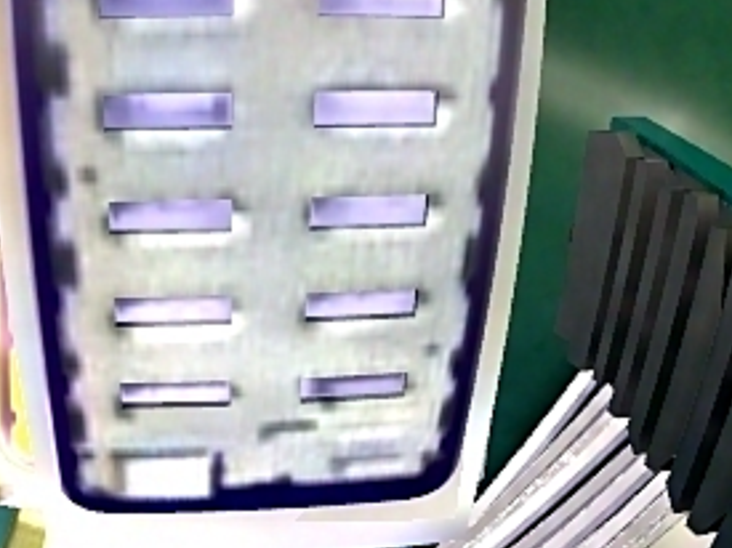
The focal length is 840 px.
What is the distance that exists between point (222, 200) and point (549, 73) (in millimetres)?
152

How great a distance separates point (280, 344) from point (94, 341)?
0.101 feet

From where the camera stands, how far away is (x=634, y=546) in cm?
21.9

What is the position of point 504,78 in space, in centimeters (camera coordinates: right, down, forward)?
(2.2, -2.9, 12.5)

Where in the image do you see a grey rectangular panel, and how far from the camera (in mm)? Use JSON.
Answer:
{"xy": [222, 277], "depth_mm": 131}

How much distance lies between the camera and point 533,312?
0.926ft

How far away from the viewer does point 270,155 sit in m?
0.123

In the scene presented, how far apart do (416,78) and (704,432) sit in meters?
0.075

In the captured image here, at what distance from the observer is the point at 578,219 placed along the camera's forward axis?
0.084m

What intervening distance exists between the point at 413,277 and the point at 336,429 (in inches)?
1.28

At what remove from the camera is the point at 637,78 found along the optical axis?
25.1 centimetres

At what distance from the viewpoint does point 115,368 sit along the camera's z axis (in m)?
0.135

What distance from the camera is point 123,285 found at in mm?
128

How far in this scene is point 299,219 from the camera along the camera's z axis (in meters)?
0.129

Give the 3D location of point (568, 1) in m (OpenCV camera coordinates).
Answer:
(0.063, -0.079, 0.237)
